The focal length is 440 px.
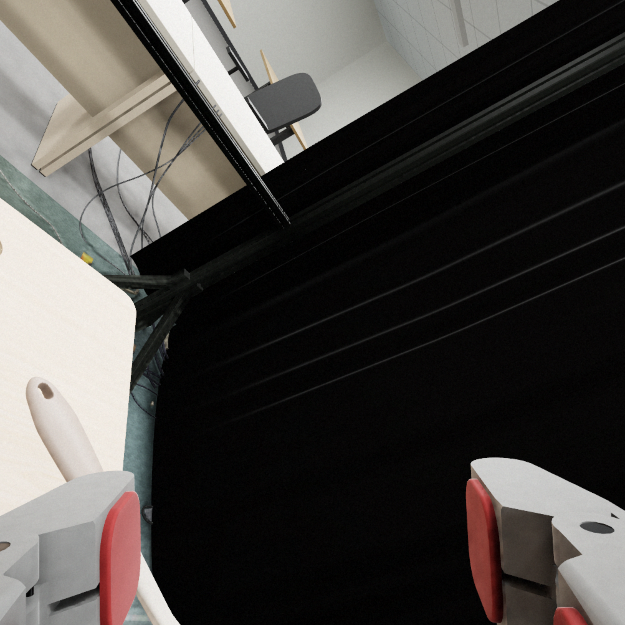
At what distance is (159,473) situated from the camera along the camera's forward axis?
5.183 feet

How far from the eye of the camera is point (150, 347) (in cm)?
159.7

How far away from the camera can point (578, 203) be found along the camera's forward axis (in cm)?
150.4

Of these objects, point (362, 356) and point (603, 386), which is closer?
point (603, 386)

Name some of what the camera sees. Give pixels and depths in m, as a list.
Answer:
- slotted spatula [74,453]: 0.287 m

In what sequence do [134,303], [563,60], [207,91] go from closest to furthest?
[563,60] → [207,91] → [134,303]

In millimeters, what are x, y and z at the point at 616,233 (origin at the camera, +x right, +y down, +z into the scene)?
(921, -240, 1353)

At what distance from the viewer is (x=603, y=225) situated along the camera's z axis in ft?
4.69

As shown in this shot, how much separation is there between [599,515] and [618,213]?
5.401ft

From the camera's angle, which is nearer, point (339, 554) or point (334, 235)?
point (339, 554)

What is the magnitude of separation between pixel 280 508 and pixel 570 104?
5.466 feet

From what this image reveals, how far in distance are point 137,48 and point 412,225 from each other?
1.20 meters

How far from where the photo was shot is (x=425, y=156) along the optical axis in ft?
4.77

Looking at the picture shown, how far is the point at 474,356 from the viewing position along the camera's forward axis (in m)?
1.35

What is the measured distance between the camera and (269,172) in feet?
4.92

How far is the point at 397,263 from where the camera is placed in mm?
1699

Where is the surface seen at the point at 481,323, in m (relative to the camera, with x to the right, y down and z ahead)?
(0.528, 0.035, 1.393)

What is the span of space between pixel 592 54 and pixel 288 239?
1097mm
